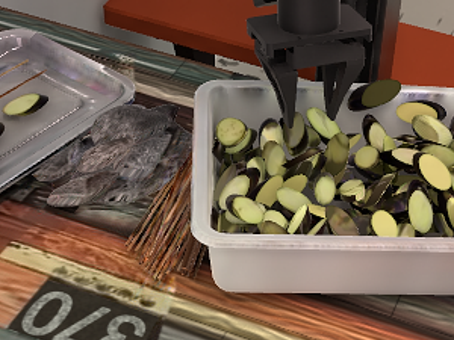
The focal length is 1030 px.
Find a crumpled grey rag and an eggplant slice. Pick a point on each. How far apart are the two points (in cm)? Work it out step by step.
Crumpled grey rag: at (108, 174), depth ≈ 105.4 cm
Eggplant slice: at (421, 197), depth ≈ 99.5 cm
Offset across the image ≈ 31.6 cm
Depth offset = 105.4 - 99.5 = 5.9 cm
Total distance = √(offset across the image² + depth offset²) = √(31.6² + 5.9²) = 32.1 cm
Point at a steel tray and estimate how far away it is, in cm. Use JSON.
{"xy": [79, 102], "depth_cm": 115.4}
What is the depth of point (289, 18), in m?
0.914
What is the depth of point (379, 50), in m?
1.559
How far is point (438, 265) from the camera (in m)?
0.943
